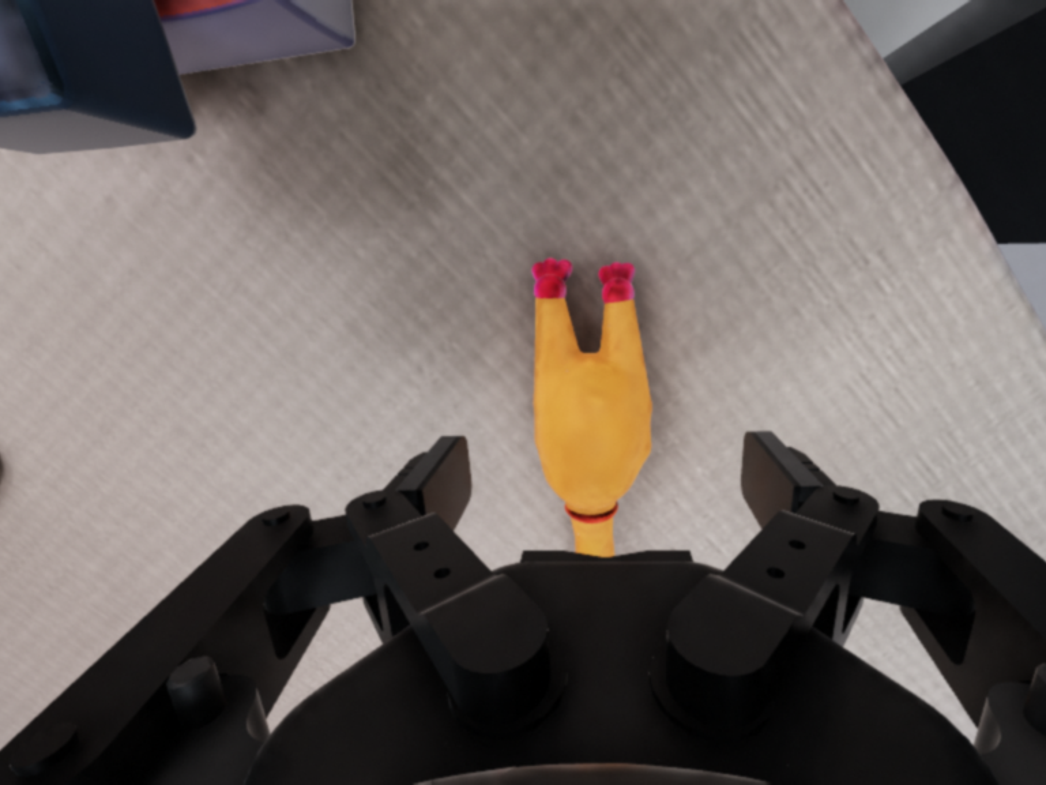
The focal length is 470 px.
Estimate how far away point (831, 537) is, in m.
0.077
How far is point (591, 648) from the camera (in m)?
0.064
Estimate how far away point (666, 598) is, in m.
0.073
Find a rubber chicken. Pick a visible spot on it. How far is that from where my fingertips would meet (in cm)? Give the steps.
Where the fingertips would meet: pixel (604, 455), depth ≈ 15.2 cm
Rubber chicken: pixel (572, 423), depth ≈ 17.3 cm
Ahead = object depth - fingertip depth = 17.3 - 15.2 = 2.1 cm
Right of the fingertips ≈ -1.0 cm
Down from the fingertips ≈ -0.9 cm
Distance = √(ahead² + right² + down²) = √(2.1² + (-1.0)² + (-0.9)²) = 2.5 cm
